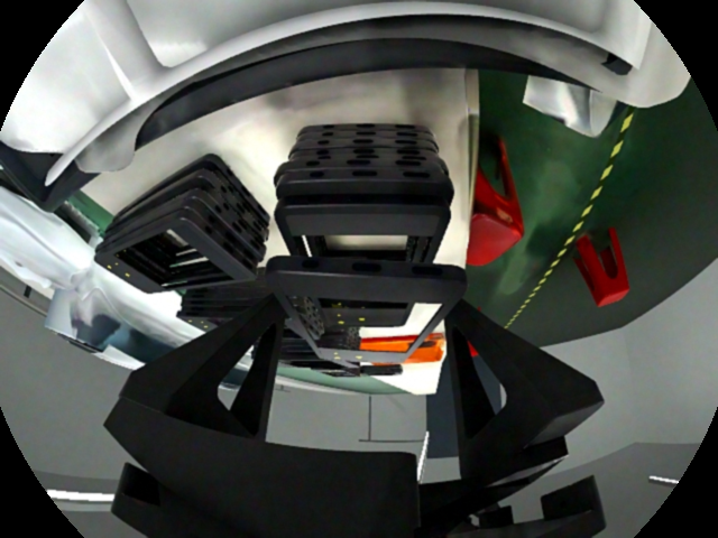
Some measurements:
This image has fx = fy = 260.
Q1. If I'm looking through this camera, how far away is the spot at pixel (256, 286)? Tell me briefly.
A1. Maybe 25.5 centimeters.

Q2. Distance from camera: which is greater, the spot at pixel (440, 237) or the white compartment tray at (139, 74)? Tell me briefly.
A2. The spot at pixel (440, 237) is further away.

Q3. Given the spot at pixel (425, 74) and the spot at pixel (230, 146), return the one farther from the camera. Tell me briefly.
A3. The spot at pixel (230, 146), by depth.

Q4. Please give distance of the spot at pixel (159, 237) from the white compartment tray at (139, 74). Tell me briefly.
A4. Estimated: 18.8 centimeters.

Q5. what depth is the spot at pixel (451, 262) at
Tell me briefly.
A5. It's roughly 24.8 centimeters from the lens.

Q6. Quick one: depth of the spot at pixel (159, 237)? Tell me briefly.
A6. Roughly 20.1 centimeters from the viewpoint.

